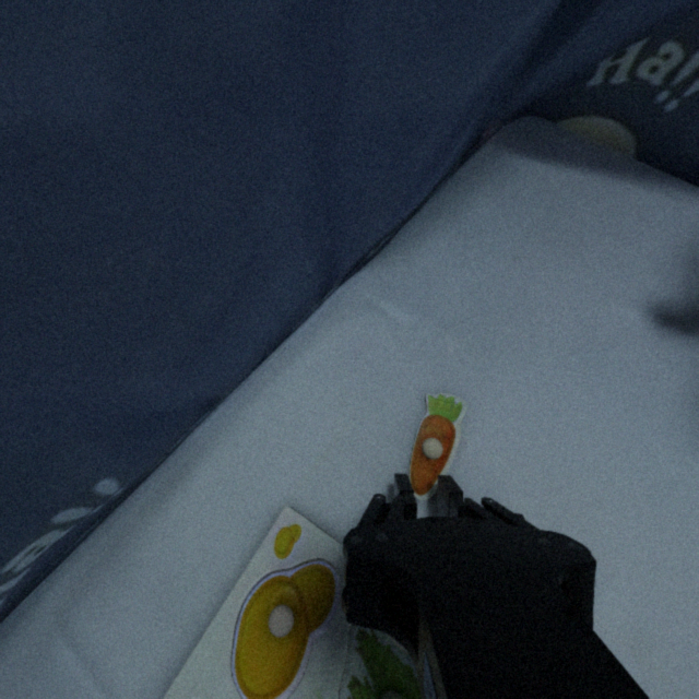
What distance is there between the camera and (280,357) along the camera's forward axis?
0.785 feet

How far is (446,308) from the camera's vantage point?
257 millimetres

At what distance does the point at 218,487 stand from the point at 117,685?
0.103 m

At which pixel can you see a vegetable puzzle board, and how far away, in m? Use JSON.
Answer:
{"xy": [304, 547], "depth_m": 0.186}

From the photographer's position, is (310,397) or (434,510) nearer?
(434,510)

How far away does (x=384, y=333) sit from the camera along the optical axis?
247 millimetres

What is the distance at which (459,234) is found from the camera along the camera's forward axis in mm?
287

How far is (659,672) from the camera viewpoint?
0.169m

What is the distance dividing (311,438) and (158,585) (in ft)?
0.389

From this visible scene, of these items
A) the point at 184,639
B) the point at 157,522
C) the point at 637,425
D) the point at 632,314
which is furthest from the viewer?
the point at 632,314

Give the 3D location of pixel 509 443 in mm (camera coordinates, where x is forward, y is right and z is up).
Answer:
(215, 109, -64)

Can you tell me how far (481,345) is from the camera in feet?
0.800

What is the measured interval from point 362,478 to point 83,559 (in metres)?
0.172

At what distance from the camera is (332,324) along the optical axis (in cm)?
25.0

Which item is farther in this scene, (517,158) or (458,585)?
(517,158)

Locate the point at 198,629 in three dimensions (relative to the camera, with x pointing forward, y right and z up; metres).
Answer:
(0.175, -0.084, -0.156)

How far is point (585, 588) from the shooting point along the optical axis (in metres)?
0.106

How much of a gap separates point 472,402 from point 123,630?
0.249 m
